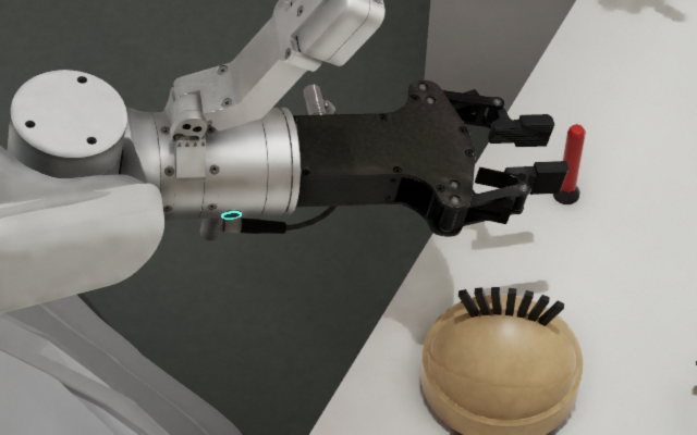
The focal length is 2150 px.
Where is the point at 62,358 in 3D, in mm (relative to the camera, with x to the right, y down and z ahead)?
(-245, 121, 1841)

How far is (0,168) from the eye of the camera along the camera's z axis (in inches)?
39.86

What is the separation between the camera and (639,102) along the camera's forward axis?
1.32 meters

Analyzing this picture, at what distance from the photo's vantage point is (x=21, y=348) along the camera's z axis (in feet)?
5.76

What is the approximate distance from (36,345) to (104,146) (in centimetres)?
81.6

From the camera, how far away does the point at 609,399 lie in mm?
1185

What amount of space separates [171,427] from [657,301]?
30.29 inches

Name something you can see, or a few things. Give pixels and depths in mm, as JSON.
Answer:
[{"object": "plunger", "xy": [578, 135], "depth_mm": 1226}, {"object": "eye", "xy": [472, 383], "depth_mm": 1139}]

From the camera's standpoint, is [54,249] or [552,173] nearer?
[54,249]

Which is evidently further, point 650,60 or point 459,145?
point 650,60

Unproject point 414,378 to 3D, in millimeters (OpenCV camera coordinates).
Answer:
(37, 90, 1190)

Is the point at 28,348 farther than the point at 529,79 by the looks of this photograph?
Yes

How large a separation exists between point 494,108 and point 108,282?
0.793 ft

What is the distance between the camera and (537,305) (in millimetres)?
1134

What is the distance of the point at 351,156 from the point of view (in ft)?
3.70

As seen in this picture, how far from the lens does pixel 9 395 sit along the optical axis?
170.9cm

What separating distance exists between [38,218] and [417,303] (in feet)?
0.95

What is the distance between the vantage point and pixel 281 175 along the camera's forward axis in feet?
3.62
